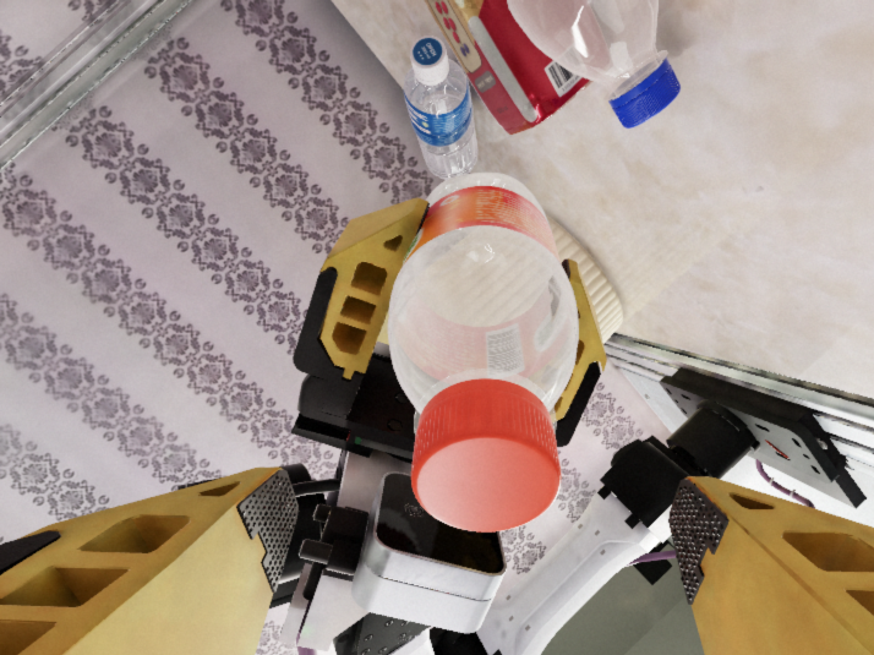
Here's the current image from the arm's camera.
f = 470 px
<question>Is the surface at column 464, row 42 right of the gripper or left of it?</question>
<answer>left</answer>
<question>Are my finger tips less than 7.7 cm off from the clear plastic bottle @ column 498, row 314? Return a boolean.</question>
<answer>true</answer>
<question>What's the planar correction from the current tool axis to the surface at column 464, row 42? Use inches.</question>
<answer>left by 0.6 in / up by 3.5 in</answer>
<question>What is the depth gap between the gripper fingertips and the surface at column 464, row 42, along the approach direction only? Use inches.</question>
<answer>9.4 in</answer>
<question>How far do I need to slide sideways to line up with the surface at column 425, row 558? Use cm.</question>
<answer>left by 1.6 cm</answer>
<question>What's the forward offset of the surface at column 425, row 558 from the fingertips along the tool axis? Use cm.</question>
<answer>1.3 cm</answer>
